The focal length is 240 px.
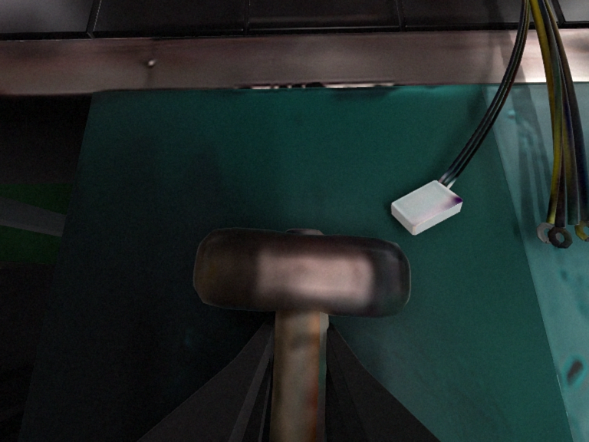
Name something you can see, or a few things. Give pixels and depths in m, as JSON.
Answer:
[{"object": "hammer", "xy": [311, 276], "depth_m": 0.089}]

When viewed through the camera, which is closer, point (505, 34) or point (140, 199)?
point (140, 199)

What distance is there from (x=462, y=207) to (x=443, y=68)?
0.09 metres

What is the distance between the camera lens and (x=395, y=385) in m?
0.11

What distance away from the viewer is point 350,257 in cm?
9.1

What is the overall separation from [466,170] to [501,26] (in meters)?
0.11

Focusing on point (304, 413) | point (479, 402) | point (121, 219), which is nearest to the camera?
point (304, 413)

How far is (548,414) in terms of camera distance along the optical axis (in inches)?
4.06

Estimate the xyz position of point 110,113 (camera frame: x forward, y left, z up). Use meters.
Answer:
(0.142, 0.107, 0.063)

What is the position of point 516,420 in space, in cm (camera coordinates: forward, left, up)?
(10.3, -9.3, -8.4)

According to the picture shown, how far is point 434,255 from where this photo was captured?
0.12m

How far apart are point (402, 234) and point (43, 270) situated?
877 mm

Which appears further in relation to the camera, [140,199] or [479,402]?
[140,199]

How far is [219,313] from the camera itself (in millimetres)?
115

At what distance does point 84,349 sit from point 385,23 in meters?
0.24

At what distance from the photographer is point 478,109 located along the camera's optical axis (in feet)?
0.46

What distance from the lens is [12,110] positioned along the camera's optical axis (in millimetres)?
159

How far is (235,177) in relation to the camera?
0.13 m
